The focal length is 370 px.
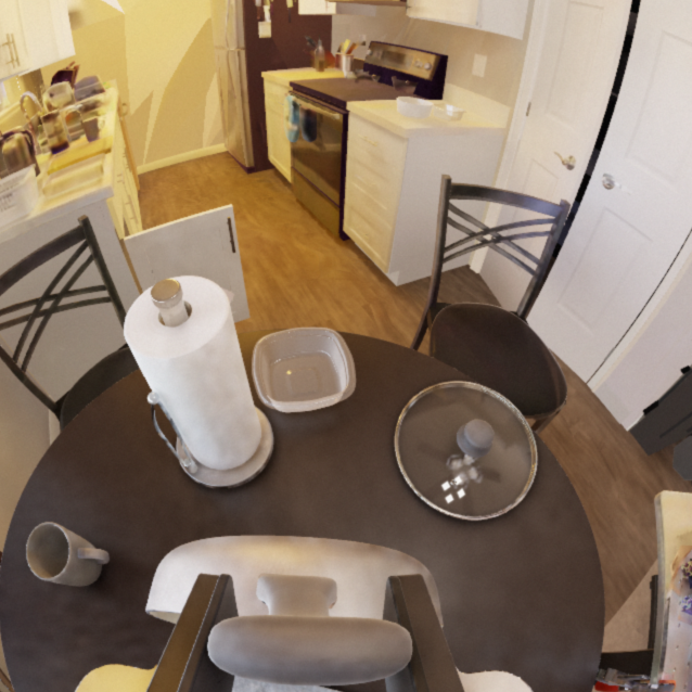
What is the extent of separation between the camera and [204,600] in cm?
5.4

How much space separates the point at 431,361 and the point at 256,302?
133.3 cm

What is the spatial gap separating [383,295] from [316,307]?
1.214 ft

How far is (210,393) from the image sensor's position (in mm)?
407

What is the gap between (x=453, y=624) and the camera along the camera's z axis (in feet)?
1.40

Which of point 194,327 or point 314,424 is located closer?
point 194,327

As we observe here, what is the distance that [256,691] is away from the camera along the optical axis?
341mm

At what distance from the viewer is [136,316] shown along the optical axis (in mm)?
379

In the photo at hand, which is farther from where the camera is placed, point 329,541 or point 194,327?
point 194,327

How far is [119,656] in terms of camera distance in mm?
341

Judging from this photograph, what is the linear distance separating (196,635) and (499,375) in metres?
1.14

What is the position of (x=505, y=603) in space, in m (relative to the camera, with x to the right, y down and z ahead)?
(0.252, 0.390, 0.444)

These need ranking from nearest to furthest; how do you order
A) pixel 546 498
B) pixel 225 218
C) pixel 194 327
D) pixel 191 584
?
1. pixel 191 584
2. pixel 194 327
3. pixel 546 498
4. pixel 225 218

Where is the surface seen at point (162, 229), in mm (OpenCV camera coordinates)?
(-630, -407, 1144)

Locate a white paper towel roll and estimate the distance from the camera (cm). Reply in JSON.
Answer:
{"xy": [193, 389], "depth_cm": 38.9}

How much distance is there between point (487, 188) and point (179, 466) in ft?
3.73

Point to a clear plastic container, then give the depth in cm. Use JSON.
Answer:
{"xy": [293, 385], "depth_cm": 68.4}

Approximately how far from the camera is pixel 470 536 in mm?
518

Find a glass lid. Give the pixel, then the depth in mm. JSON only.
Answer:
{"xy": [478, 453], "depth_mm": 575}

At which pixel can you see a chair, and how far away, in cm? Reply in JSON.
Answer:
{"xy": [482, 346], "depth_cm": 114.5}

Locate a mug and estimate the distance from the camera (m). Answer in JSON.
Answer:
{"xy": [63, 555], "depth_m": 0.409}

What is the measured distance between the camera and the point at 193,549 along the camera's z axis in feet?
0.75
